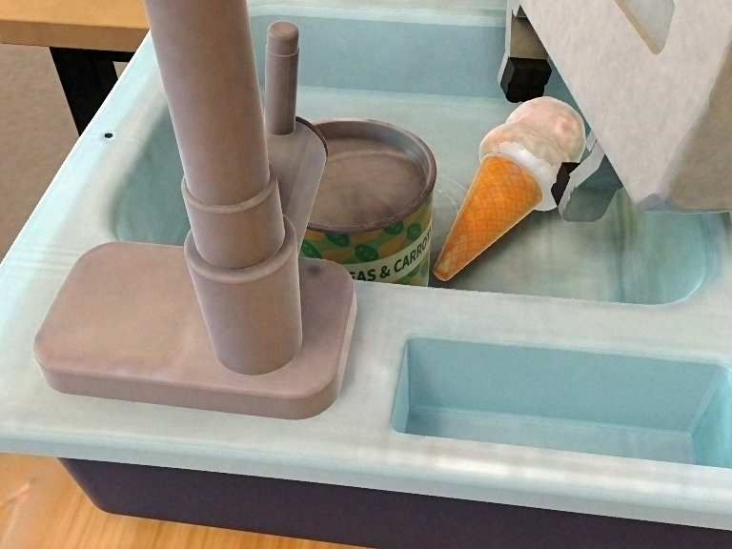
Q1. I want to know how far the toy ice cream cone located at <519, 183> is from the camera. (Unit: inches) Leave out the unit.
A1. 12.9

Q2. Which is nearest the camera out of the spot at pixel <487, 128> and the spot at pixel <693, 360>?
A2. spot at pixel <693, 360>

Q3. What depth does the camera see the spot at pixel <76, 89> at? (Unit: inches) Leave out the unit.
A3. 27.0

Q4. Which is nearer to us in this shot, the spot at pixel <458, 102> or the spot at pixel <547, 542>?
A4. spot at pixel <547, 542>

